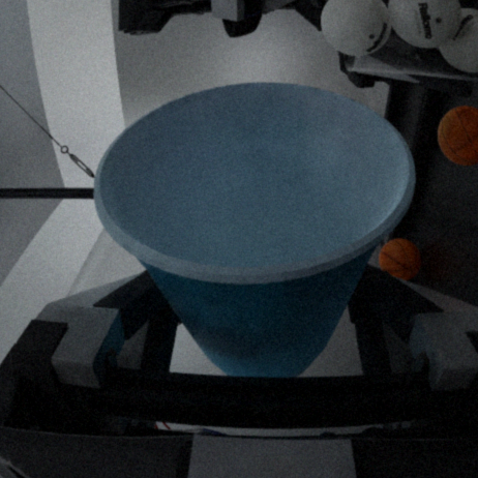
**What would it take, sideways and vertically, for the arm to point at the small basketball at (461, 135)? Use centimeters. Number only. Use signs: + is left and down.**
(-19.0, -3.1)

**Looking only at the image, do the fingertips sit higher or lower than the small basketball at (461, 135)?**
Lower

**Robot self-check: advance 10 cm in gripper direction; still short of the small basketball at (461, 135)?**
Yes

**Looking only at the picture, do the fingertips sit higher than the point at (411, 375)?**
Yes

